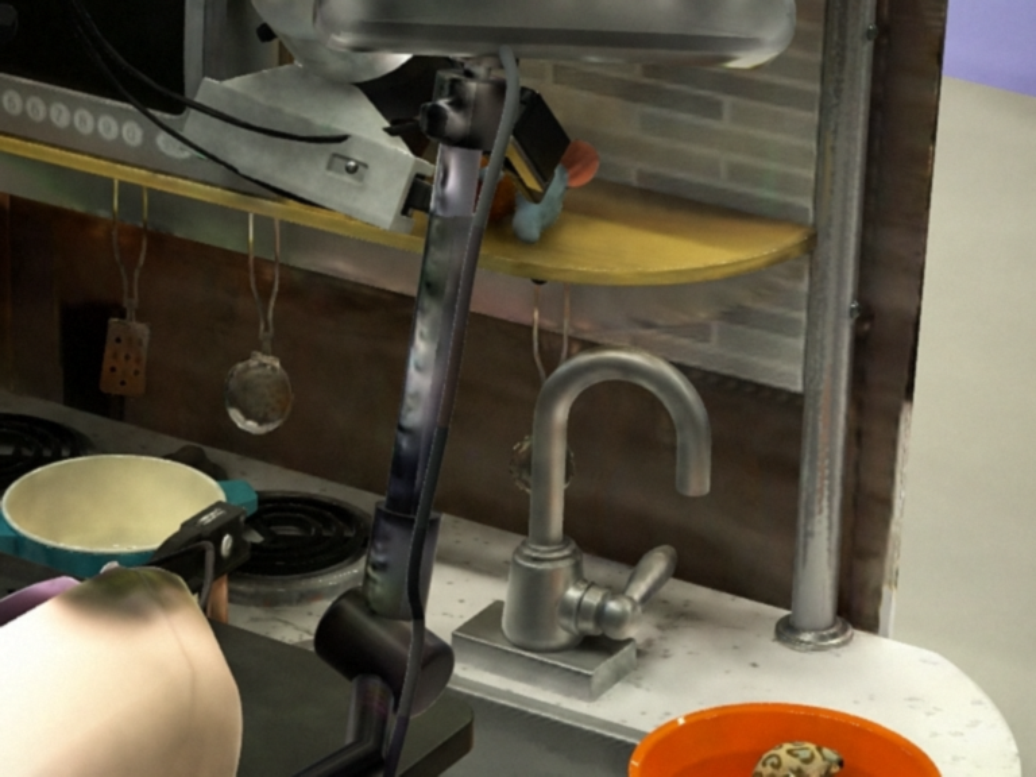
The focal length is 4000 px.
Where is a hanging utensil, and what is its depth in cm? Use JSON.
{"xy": [265, 379], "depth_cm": 236.1}
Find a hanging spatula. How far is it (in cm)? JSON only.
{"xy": [108, 378], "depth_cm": 240.3}
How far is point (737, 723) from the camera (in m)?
2.091
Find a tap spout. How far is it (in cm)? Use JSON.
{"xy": [583, 368], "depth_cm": 214.0}
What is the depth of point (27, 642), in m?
1.468
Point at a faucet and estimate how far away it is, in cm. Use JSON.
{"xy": [511, 646], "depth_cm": 220.1}
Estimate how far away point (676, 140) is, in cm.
219.2
